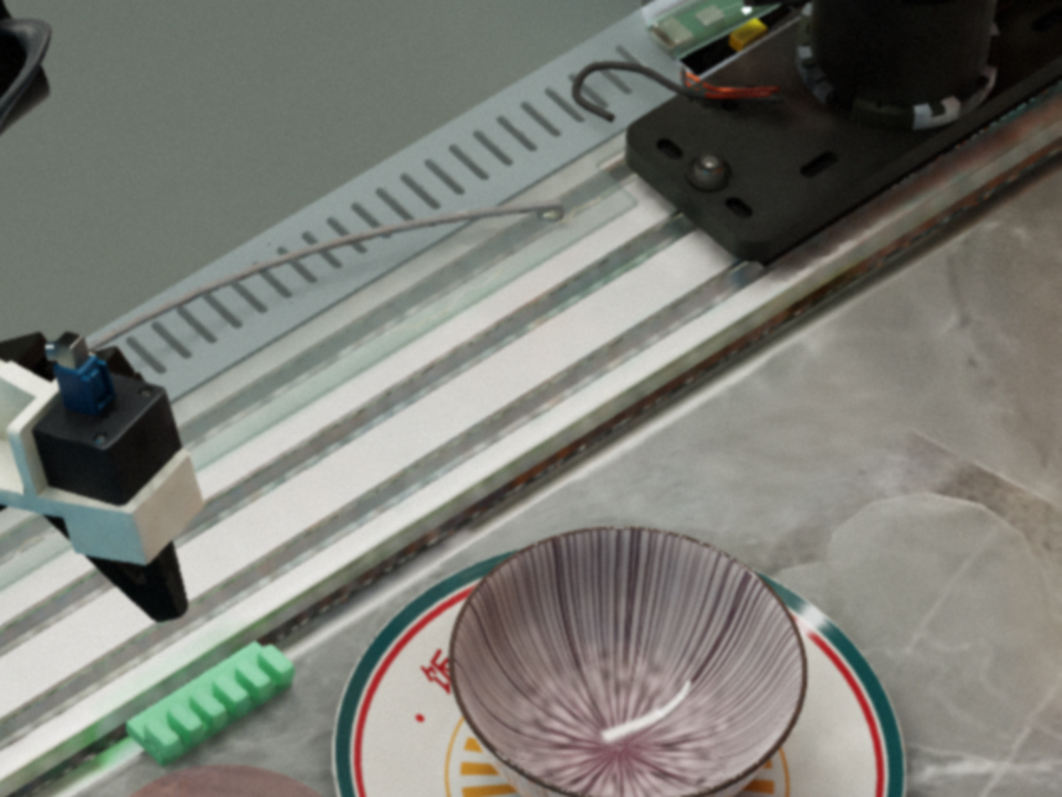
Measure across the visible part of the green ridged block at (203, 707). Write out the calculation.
Physical size: about 5.5 cm
Opposite edges: (141, 746), (285, 656)
Size in the image = sqrt((285 - 141)^2 + (746 - 656)^2) = 170 px
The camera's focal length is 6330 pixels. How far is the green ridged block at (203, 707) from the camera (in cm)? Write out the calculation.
Distance = focal length * physical size / size in the image = 6330 * 5.5 / 170 = 204.8 cm
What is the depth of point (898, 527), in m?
2.080
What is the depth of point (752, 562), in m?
2.070
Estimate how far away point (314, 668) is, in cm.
204.0
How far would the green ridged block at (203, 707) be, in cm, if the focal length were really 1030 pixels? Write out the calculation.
Distance = focal length * physical size / size in the image = 1030 * 5.5 / 170 = 33.3 cm
